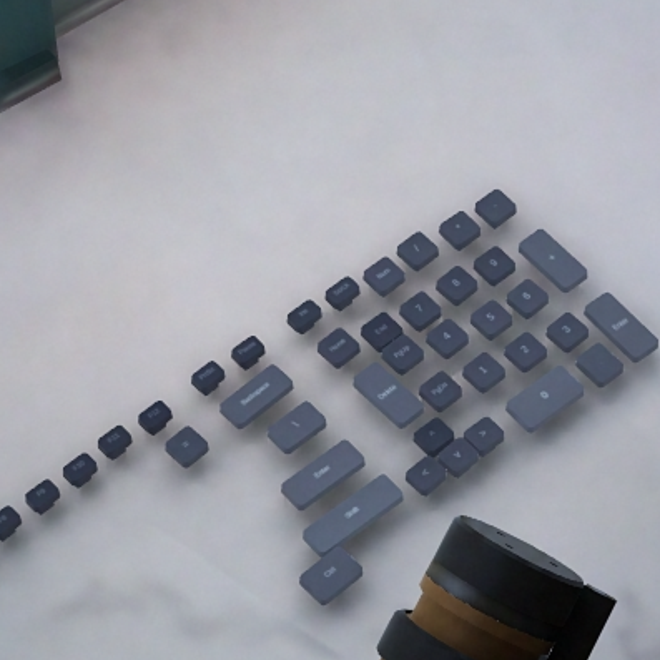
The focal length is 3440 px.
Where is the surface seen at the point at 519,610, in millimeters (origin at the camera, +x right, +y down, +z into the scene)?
(64, 95, 1169)

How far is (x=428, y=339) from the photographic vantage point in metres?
1.613

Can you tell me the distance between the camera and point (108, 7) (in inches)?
68.44

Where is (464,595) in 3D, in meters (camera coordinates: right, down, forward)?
(0.046, 0.090, 1.171)

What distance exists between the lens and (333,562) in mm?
1546

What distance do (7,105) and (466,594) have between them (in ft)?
1.987

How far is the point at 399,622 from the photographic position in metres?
1.183

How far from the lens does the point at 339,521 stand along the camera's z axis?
5.112 feet

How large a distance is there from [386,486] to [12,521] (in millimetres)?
171

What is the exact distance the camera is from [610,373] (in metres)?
1.601

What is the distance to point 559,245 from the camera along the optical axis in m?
1.642

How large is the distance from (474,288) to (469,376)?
0.051 meters

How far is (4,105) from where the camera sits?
1.702 metres

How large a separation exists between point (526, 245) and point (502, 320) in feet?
0.146

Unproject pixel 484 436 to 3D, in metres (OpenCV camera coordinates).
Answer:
(0.071, 0.049, 1.583)

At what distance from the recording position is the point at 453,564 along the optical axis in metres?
1.177
